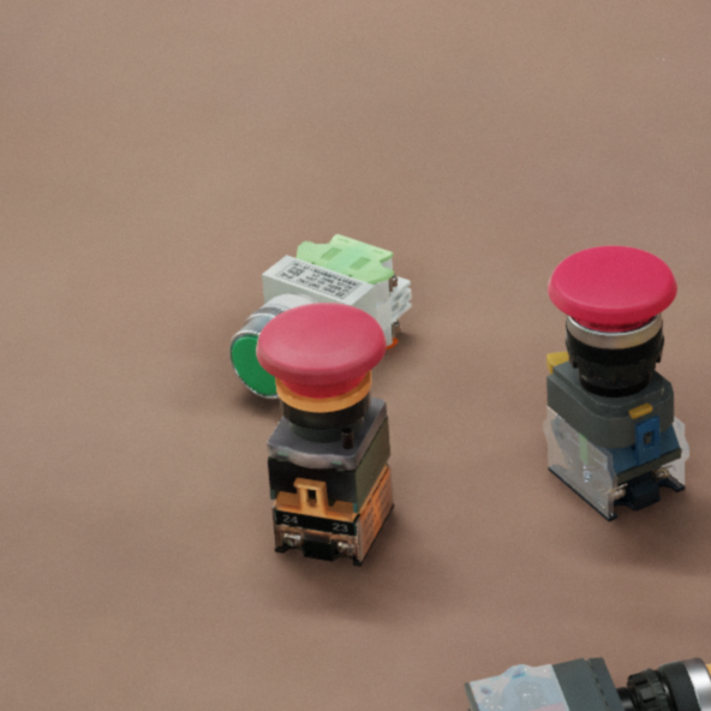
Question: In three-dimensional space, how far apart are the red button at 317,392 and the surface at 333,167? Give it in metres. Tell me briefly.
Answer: approx 0.239 m

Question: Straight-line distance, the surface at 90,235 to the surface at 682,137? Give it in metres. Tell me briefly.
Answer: My estimate is 0.220 m.

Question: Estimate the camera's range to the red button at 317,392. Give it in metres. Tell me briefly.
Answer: Its depth is about 0.984 m.

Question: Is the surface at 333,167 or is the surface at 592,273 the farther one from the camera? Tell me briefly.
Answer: That's the surface at 333,167.

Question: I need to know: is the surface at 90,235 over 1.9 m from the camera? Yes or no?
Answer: no

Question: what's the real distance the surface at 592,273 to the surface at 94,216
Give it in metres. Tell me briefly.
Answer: Approximately 0.255 m.

